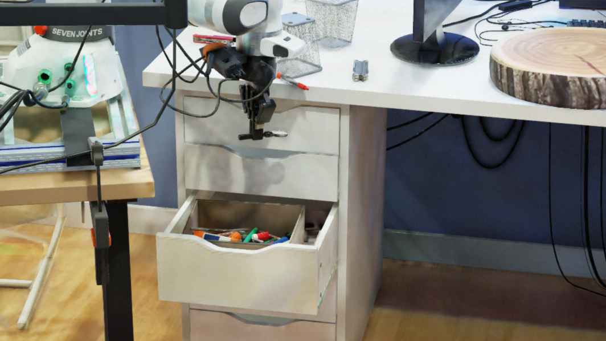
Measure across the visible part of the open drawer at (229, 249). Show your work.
Real span ≈ 38.9 cm
Endpoints: (156, 245), (338, 257)
Span in pixels = √((338 - 156)² + (257 - 245)²) = 182 px
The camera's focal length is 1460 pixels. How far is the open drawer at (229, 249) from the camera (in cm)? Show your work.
Depth = focal length · real span / span in pixels = 1460 · 38.9 / 182 = 312.1 cm
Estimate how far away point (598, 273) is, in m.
3.793
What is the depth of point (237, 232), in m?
3.014
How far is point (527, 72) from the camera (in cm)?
285.1
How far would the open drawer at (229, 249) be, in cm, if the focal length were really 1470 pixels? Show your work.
Depth = focal length · real span / span in pixels = 1470 · 38.9 / 182 = 314.2 cm
